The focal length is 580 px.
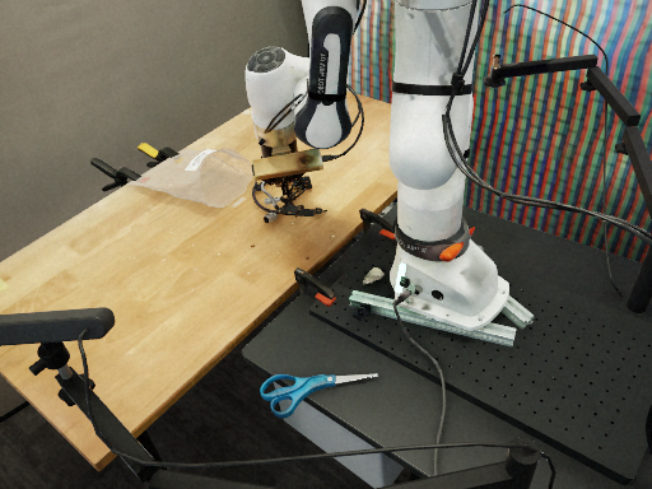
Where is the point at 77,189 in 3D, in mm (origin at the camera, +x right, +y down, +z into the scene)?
(-744, -166, 1727)

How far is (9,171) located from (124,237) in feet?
1.553

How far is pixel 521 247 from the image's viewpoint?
121.6cm

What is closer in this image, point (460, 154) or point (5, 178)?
point (460, 154)

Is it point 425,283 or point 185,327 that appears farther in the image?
point 185,327

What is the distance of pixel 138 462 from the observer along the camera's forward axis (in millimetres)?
652

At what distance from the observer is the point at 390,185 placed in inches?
55.74

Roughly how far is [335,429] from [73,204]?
1.131 m

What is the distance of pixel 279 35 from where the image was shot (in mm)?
2087

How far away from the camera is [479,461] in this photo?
88.1cm

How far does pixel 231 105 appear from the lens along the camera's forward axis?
204.5cm

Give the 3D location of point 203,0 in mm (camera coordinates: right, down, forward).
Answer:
(-383, -759, 1800)

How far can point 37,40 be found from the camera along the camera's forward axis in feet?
4.870

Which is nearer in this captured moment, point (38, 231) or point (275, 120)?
point (275, 120)

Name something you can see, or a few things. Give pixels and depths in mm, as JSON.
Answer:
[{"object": "blue scissors", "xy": [302, 392], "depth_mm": 987}, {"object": "clear plastic bag", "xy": [192, 182], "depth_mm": 1343}, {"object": "black clamp", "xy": [105, 167], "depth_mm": 1523}]

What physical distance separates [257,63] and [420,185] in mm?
388

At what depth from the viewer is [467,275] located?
3.263ft

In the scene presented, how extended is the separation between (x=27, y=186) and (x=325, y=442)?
3.631 ft
